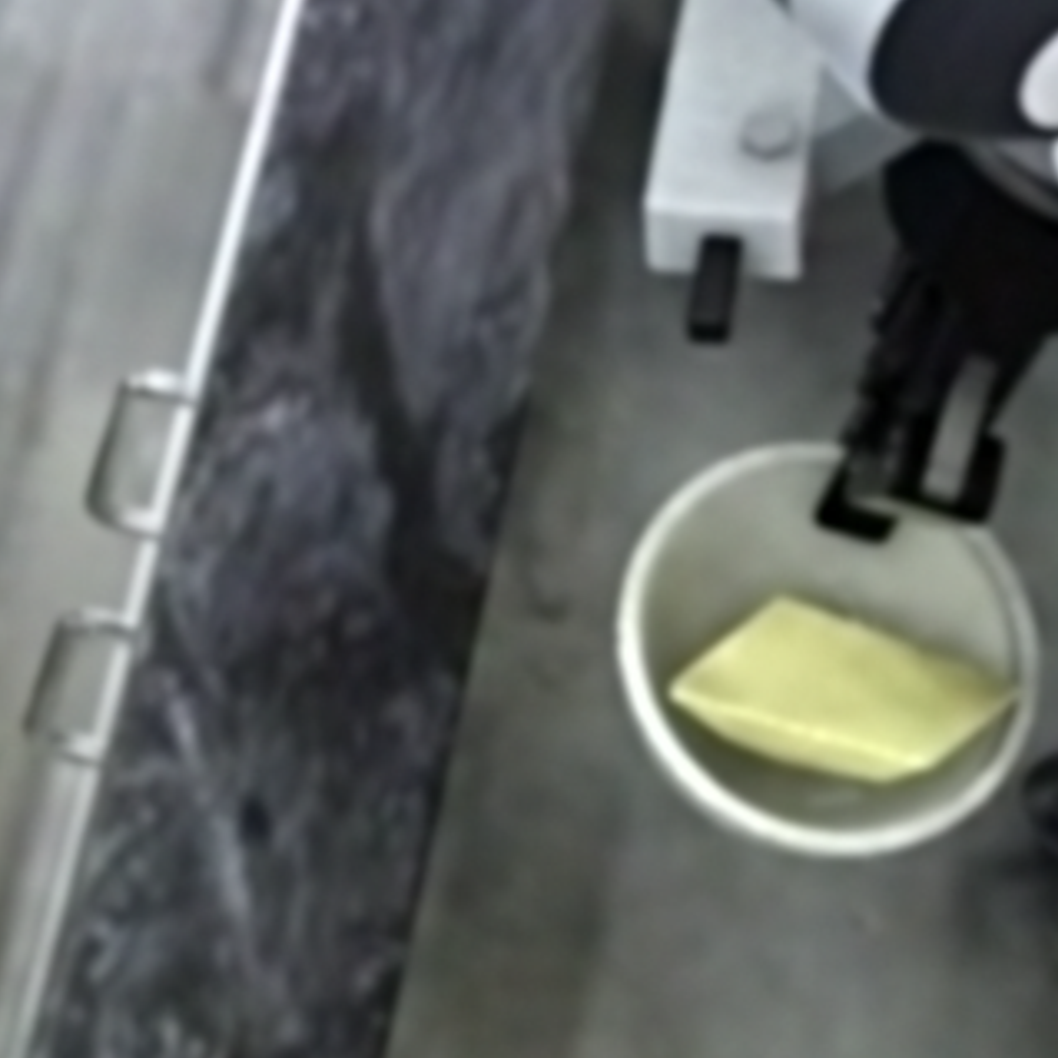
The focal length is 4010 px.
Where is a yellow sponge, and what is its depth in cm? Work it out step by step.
Pixel: (807, 688)
Opposite edges: (713, 653), (958, 743)
Size in the image = √((958 − 713)² + (743 − 653)²) = 261 px
True size ≈ 6.8 cm
Distance = focal length × true size / size in the image = 4010 × 6.8 / 261 = 104.5 cm
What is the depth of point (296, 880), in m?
1.035
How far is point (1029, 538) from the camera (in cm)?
127.7
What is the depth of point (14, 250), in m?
2.002
